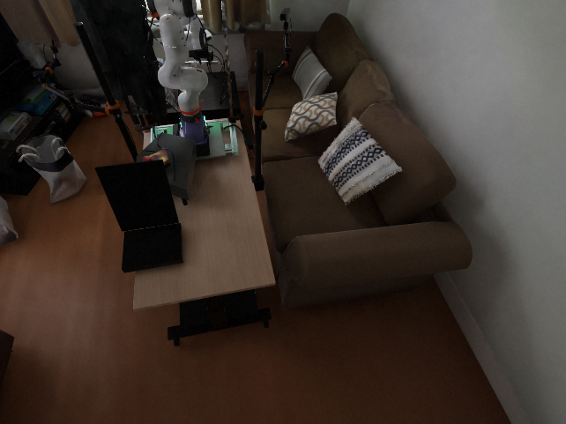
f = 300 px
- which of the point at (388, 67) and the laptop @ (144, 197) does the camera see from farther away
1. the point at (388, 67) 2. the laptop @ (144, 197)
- 1.
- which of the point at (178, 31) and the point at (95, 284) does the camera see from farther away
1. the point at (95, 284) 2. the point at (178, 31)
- 1.
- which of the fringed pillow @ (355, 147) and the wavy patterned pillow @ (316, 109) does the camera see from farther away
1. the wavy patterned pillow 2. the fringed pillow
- 1.
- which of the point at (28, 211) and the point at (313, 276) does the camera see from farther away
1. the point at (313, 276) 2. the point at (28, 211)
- 2.
